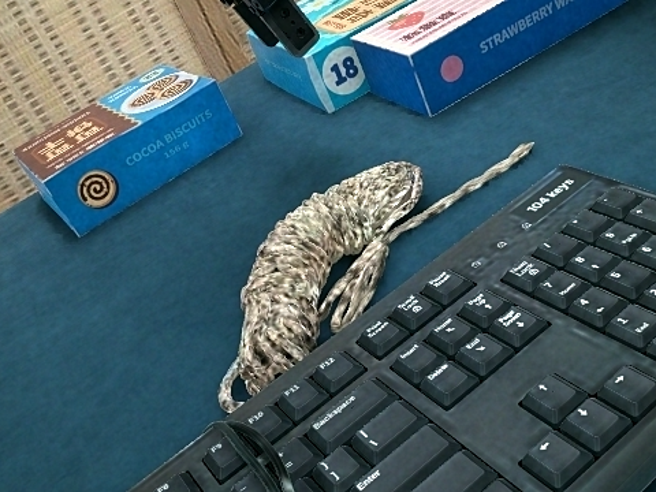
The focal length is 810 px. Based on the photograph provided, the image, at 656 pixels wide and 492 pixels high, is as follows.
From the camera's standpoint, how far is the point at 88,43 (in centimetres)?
102.3

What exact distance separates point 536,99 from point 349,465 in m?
0.32

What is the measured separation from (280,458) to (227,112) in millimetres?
422

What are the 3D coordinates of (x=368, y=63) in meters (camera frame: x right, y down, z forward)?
(0.031, -0.140, 0.621)

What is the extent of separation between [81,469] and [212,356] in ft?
0.28

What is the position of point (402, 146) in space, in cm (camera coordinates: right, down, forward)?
(5.1, -6.8, 55.2)

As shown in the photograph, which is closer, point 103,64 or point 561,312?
point 561,312

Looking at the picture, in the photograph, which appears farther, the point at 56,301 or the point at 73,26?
the point at 73,26

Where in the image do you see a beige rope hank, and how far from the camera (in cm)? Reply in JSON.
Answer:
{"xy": [371, 205], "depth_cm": 44.8}

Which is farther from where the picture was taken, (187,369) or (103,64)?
(103,64)

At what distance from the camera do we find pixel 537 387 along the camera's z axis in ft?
0.97

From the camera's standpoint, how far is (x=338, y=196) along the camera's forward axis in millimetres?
453

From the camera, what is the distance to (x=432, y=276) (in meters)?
0.38

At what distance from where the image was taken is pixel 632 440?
26.9cm

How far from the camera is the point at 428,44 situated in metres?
0.55

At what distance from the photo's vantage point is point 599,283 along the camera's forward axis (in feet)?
1.09

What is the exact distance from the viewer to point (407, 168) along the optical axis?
18.83 inches

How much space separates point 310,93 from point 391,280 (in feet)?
0.93
